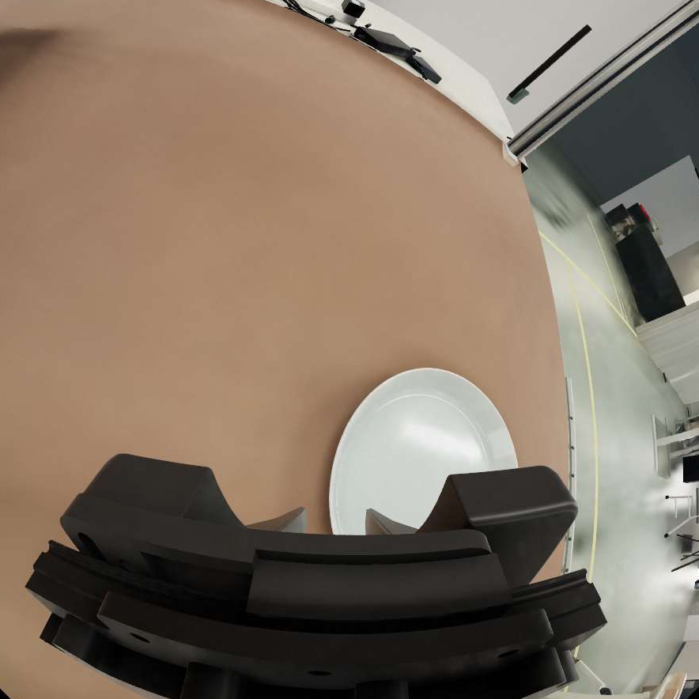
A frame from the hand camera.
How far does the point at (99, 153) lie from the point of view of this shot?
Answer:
19.3 cm
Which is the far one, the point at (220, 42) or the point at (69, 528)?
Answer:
the point at (220, 42)
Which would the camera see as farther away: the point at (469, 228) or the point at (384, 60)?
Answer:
the point at (384, 60)
